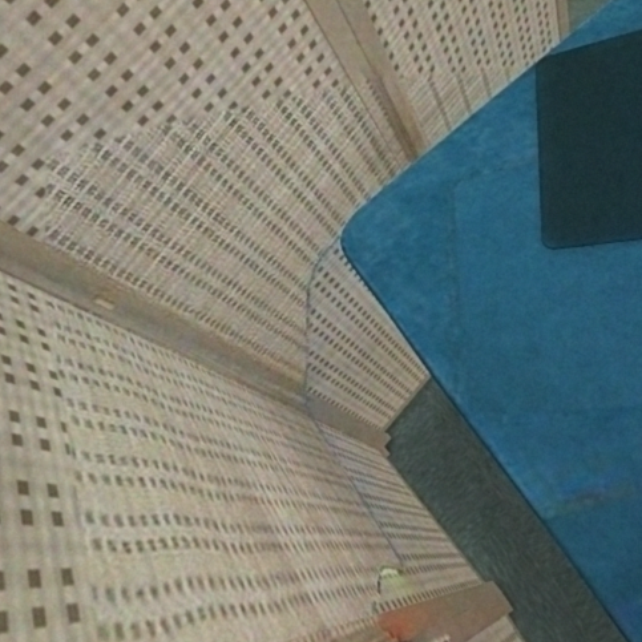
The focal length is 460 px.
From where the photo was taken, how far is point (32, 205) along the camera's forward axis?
0.519 metres

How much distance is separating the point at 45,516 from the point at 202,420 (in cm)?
25.7

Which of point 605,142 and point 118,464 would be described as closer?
point 118,464

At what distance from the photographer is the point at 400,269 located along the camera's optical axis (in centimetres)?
55.0

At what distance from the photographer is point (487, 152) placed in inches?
21.81

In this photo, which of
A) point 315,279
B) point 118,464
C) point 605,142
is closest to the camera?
point 118,464

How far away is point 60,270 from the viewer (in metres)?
0.567

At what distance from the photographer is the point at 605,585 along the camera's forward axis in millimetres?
327

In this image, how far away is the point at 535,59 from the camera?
0.862 metres

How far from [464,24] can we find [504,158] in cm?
31.7

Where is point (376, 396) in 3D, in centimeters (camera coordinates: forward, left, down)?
(110.7, -14.5, 18.2)

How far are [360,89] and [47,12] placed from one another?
1.156 ft

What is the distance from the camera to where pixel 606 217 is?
437 mm

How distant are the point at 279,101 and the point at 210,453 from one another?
425 mm

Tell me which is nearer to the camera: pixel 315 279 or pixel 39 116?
pixel 39 116

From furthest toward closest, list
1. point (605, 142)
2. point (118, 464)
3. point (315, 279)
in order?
1. point (315, 279)
2. point (605, 142)
3. point (118, 464)

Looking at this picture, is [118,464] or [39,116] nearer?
[118,464]

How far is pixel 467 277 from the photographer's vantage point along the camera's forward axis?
1.632ft

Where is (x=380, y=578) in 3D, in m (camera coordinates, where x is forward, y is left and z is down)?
(0.603, -0.084, 0.336)

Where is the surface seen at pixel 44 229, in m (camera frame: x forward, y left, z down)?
(0.538, 0.285, -0.098)

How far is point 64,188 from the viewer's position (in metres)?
0.523

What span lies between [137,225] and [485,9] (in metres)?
0.637

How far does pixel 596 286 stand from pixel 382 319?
55.1 centimetres
